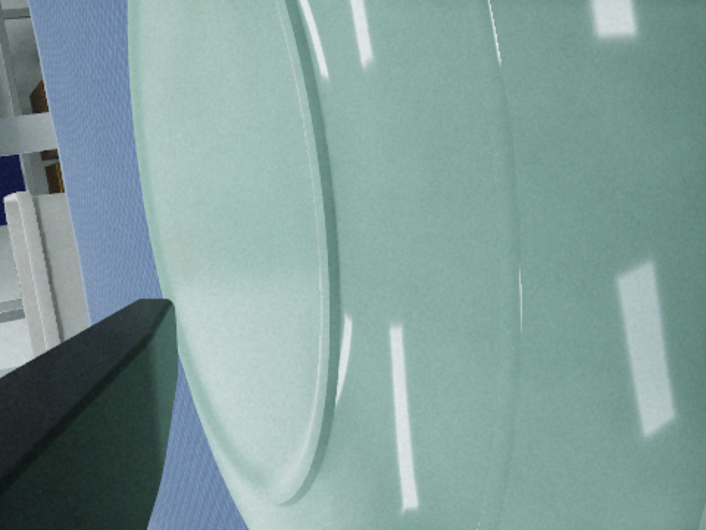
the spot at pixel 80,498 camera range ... 7.6 cm
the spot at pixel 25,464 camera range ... 6.6 cm
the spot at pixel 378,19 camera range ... 9.7 cm
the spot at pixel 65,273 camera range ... 140.9 cm
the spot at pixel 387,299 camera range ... 10.5 cm
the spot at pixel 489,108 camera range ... 8.9 cm
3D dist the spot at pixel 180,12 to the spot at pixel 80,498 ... 10.7 cm
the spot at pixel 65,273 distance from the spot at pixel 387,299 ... 138.0 cm
